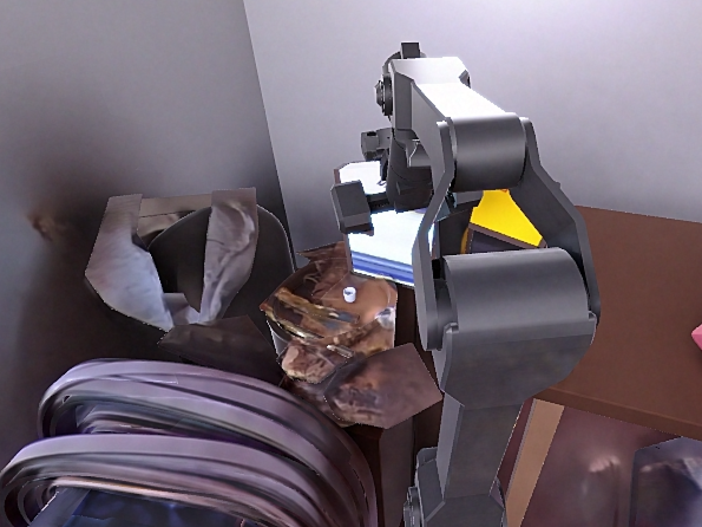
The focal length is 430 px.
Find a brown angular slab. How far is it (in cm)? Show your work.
Pixel: (375, 386)
Opposite edges: (334, 415), (424, 365)
Size in the image = √((424 - 334)² + (415 - 365)²) = 103 px
Real size ≈ 16.2 cm
Depth = focal length · real size / size in the image = 430 · 16.2 / 103 = 67.6 cm
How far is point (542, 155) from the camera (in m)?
1.681
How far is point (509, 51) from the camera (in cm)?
147.9
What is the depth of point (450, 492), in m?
0.331
